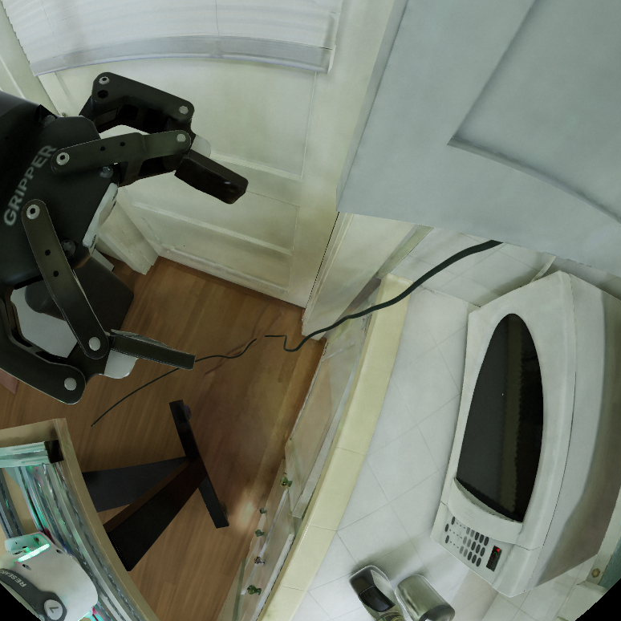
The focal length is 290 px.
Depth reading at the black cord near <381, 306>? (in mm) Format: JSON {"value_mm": 458}
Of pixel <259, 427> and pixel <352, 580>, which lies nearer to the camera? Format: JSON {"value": "pixel <352, 580>"}
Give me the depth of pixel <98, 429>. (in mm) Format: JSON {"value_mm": 1174}
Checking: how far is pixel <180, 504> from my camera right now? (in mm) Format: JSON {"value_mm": 739}
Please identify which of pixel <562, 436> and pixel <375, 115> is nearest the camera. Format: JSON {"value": "pixel <375, 115>"}
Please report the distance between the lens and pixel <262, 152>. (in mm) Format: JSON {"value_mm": 543}
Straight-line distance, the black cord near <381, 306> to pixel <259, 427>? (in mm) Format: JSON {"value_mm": 1069}
